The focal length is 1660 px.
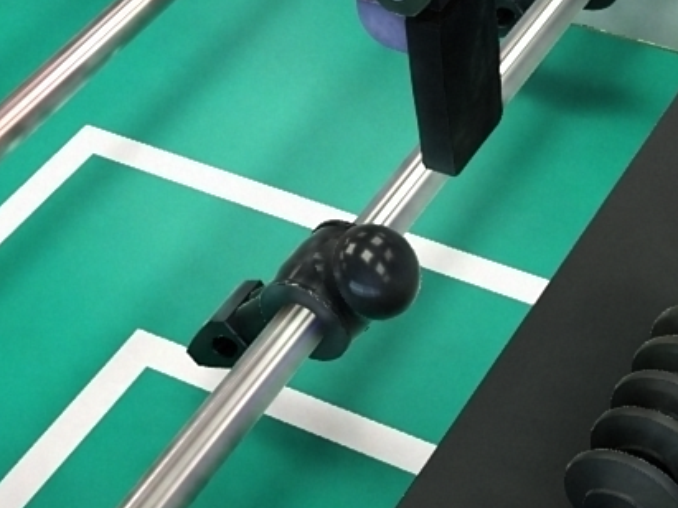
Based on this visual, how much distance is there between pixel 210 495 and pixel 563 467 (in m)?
0.185

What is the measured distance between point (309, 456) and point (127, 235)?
140 mm

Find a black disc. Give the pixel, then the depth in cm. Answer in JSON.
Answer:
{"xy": [634, 485], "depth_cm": 37.1}

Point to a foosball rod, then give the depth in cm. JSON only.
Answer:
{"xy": [287, 315], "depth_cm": 50.8}

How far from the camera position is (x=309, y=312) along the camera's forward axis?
509 millimetres

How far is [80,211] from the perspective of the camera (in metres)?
0.679

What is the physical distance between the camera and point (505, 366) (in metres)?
0.441

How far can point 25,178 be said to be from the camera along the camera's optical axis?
2.288ft

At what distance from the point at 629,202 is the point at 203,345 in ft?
0.529

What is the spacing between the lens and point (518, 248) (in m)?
0.639

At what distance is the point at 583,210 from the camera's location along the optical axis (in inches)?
25.65

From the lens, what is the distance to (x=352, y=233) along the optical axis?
501 mm

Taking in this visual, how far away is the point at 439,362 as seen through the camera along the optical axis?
1.972 ft

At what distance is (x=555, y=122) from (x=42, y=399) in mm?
241

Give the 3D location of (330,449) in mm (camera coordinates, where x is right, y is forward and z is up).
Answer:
(-3, 577, -68)

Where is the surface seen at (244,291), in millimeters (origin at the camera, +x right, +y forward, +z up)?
(-31, 560, -12)
